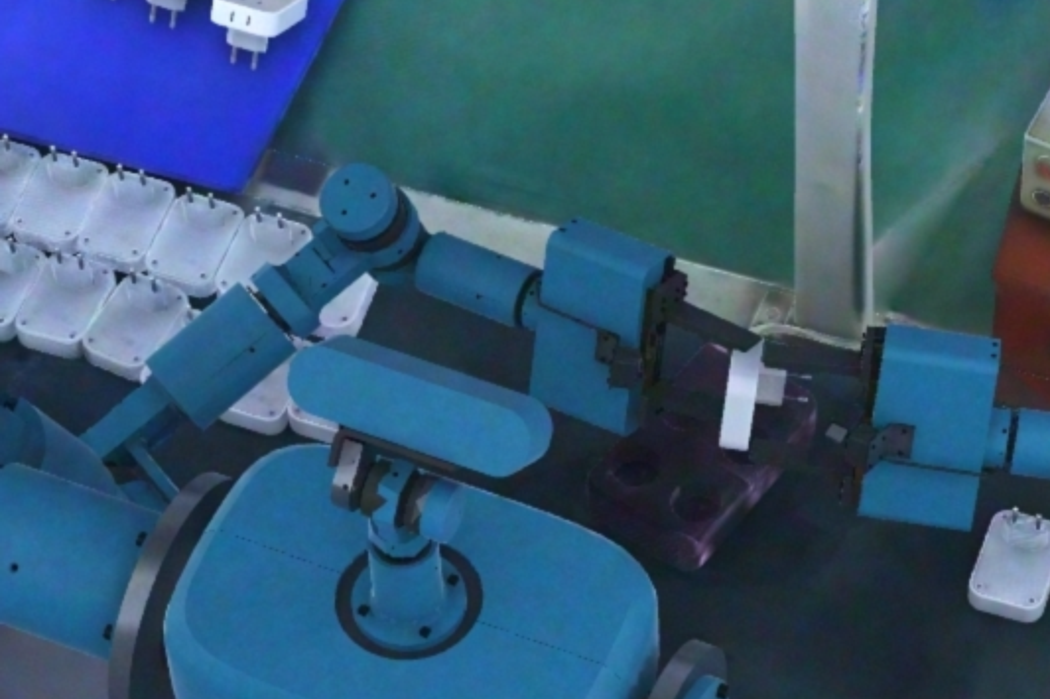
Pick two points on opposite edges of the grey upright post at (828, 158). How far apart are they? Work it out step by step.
Actual size ~ 5.9 cm
Edges: (796, 158), (870, 158)
Apparent size = 870 - 796 = 74 px
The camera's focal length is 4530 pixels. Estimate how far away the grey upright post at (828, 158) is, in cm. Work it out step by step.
Distance from the camera = focal length * actual size / apparent size = 4530 * 5.9 / 74 = 361.2 cm
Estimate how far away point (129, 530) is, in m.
2.897
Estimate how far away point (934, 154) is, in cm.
374.9
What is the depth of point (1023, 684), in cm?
345.2
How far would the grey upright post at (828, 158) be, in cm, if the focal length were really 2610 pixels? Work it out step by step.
Distance from the camera = focal length * actual size / apparent size = 2610 * 5.9 / 74 = 208.1 cm
